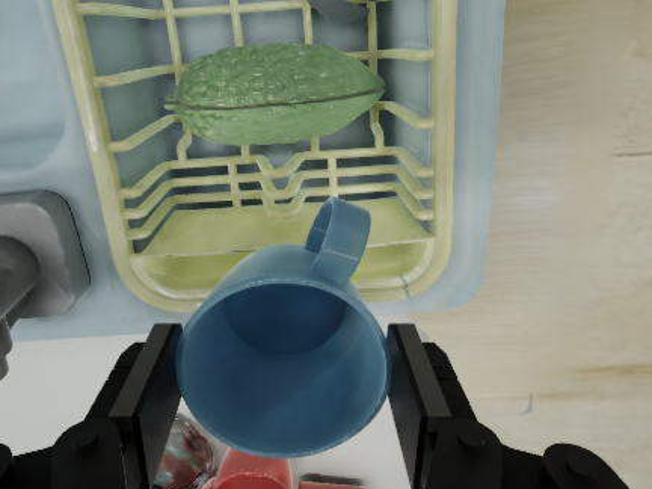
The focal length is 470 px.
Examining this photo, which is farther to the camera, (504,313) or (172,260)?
(504,313)

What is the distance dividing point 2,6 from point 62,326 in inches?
6.17

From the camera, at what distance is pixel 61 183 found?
187 mm

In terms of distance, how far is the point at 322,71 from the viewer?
193mm

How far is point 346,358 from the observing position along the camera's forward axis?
16.3 cm

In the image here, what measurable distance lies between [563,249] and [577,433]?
0.507ft

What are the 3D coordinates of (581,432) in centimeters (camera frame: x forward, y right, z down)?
(37.3, 18.7, 13.7)

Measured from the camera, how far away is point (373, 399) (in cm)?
14.2

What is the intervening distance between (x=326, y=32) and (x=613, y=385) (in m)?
0.315

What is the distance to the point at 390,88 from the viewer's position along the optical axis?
0.233 m

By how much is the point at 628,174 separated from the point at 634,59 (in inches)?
2.61

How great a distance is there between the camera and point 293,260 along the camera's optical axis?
0.448 feet

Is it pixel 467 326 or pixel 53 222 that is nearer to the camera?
pixel 53 222

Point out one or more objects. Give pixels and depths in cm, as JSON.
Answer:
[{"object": "gray faucet", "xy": [15, 255], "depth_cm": 17.3}, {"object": "yellow-green dish rack", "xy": [184, 240], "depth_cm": 20.6}, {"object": "green bitter melon", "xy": [295, 80], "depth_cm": 19.1}, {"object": "blue cup", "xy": [290, 322], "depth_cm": 17.1}]

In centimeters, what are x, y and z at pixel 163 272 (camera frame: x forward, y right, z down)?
(20.9, -7.3, 1.2)

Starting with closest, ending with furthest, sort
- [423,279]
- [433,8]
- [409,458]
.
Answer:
[409,458]
[433,8]
[423,279]

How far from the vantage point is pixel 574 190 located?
0.292 meters

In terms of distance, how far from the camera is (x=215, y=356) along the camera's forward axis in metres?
0.156
